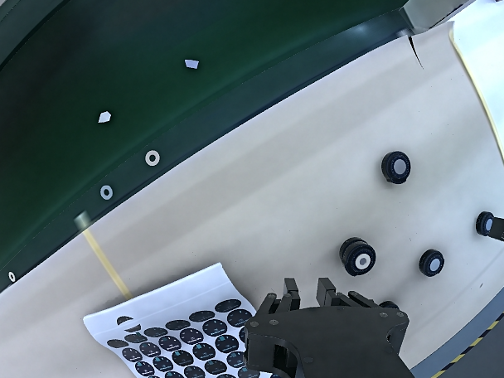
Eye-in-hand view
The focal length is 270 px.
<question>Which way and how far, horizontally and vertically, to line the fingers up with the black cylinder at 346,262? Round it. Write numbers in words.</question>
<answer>Four centimetres right and one centimetre up.</answer>
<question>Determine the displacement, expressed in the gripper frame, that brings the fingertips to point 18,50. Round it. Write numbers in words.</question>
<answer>Thirty-six centimetres left, twenty-six centimetres up and seven centimetres forward.</answer>
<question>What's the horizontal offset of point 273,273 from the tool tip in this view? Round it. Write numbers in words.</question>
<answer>Two centimetres left.</answer>
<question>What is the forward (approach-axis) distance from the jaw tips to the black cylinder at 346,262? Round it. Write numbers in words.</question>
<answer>Three centimetres.</answer>
